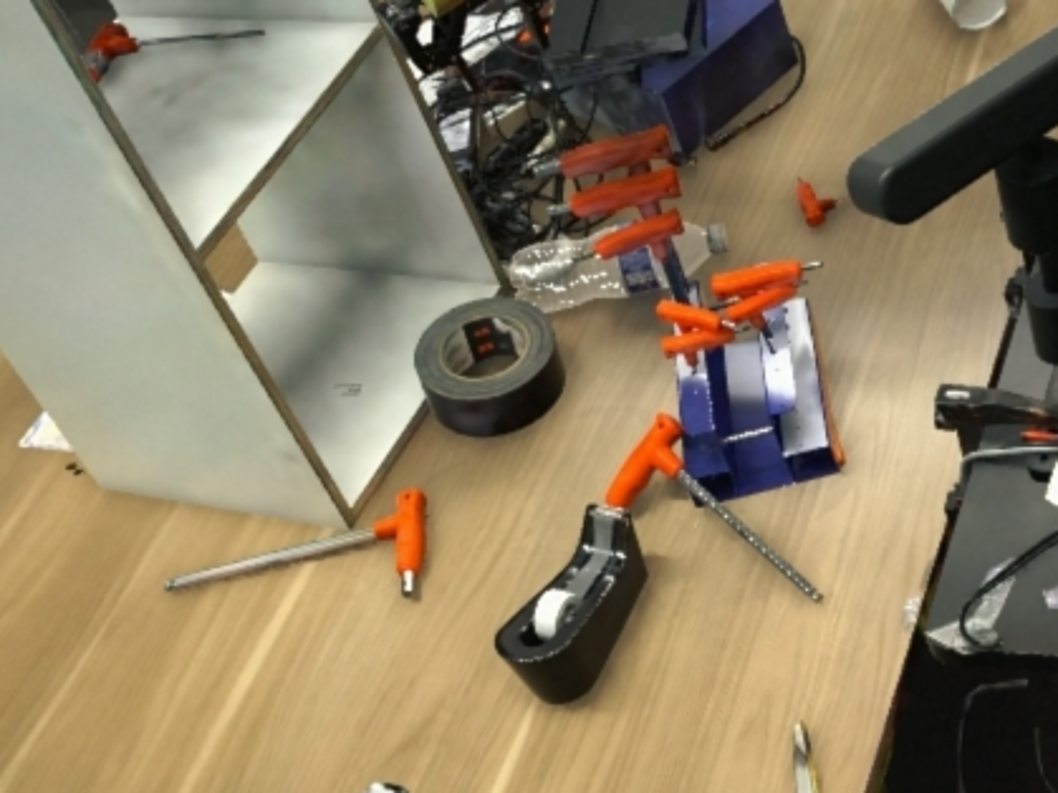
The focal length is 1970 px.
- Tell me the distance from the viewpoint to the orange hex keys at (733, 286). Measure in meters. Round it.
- Approximately 1.6 m.
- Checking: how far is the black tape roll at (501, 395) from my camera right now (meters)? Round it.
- 1.7 m or so.
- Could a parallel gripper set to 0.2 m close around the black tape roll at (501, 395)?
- Yep.
